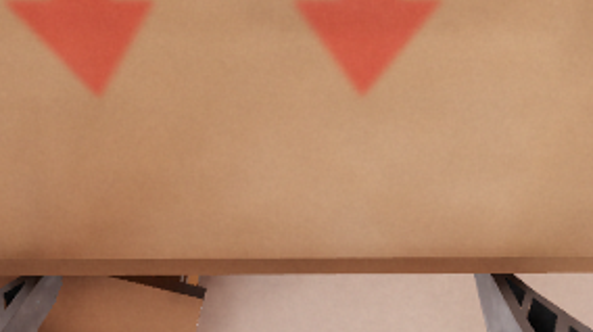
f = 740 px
Input: How far does the spot at pixel x=5, y=278 sit from the gripper fingertips?
A: 20.2 inches
B: 10.1 inches
C: 5.1 inches
D: 2.5 inches
Output: D: 2.5 inches
